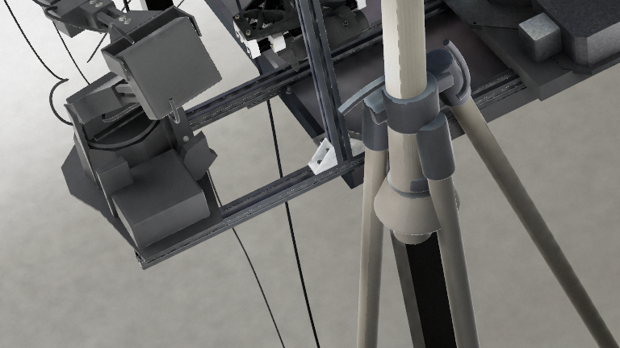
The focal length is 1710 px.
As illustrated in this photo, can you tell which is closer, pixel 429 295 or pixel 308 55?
pixel 308 55

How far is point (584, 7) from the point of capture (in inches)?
77.38

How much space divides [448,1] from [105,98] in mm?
465

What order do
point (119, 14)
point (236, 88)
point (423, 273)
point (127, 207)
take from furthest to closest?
point (423, 273), point (236, 88), point (127, 207), point (119, 14)

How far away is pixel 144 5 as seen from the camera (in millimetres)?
3175

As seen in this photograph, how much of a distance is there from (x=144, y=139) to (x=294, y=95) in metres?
0.23

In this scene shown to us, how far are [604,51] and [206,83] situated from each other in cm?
51.6

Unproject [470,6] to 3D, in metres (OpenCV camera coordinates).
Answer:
(0.194, -0.204, 2.069)

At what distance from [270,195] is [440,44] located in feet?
1.03

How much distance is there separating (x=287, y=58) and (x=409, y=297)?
44.6 centimetres

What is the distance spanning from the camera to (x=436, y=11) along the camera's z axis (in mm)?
2126

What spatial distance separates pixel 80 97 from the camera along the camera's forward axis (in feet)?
6.27

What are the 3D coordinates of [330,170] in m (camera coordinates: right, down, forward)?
(0.024, -0.004, 1.953)

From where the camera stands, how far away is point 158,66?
5.491 ft

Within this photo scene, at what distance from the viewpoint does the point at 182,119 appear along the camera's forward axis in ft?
6.69

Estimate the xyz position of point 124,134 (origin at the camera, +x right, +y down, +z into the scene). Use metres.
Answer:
(-0.209, -0.044, 1.929)

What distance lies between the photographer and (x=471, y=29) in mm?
2101

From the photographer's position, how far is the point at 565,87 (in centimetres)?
197.8

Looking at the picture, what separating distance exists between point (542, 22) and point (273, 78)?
334mm

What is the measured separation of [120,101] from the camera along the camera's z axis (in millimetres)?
1860

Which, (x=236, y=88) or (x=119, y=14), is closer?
(x=119, y=14)

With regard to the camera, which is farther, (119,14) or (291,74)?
(291,74)

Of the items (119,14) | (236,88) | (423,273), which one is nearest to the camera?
(119,14)
